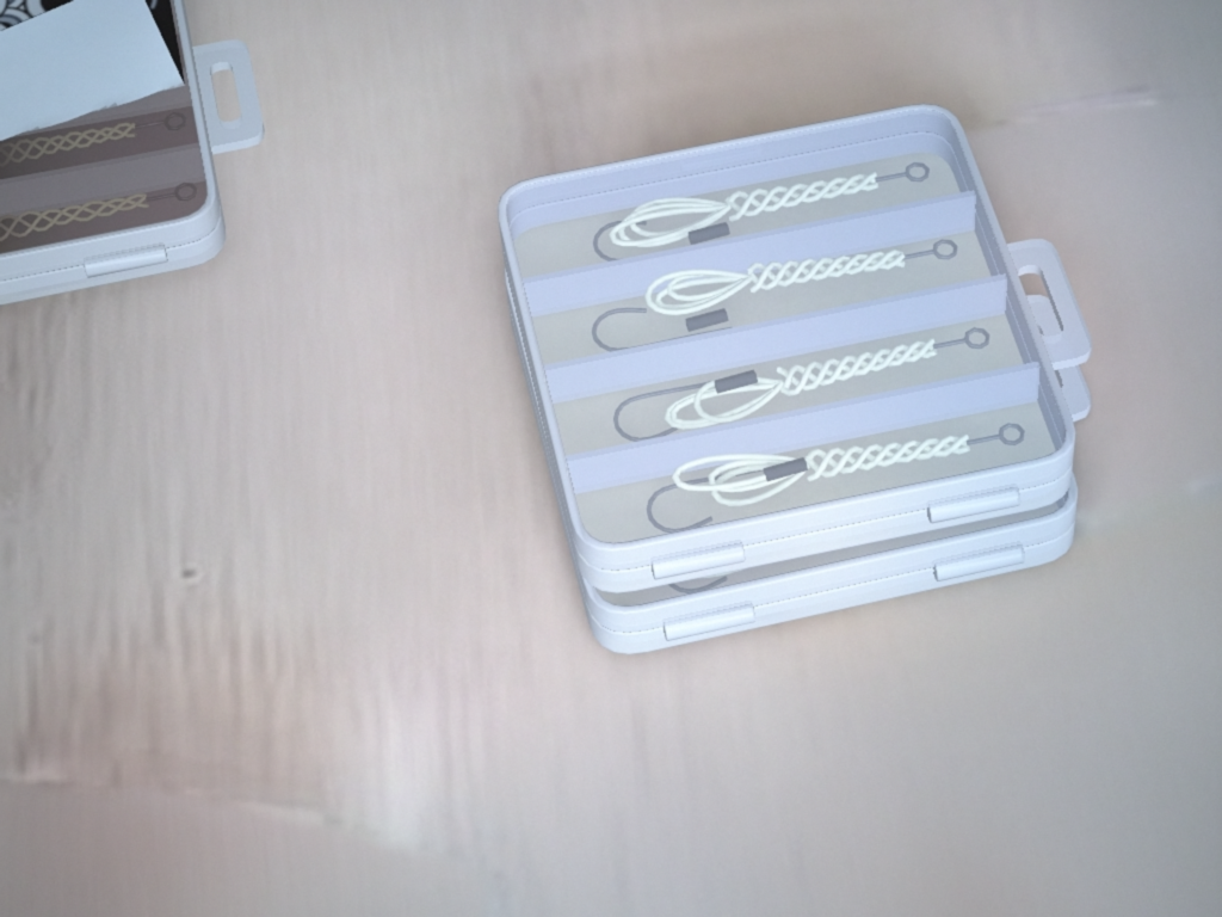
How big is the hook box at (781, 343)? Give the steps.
Actual size ≈ 7.6 cm
Edges: (535, 394), (1070, 285)
Apparent size = √((1070 - 535)² + (394 - 285)²) = 546 px
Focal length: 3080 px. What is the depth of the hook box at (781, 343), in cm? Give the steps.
Depth = focal length · actual size / apparent size = 3080 · 7.6 / 546 = 42.9 cm
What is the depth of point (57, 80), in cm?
45.1
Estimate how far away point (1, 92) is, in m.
0.45
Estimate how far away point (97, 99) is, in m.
0.46
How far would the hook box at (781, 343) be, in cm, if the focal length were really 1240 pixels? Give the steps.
Depth = focal length · actual size / apparent size = 1240 · 7.6 / 546 = 17.3 cm
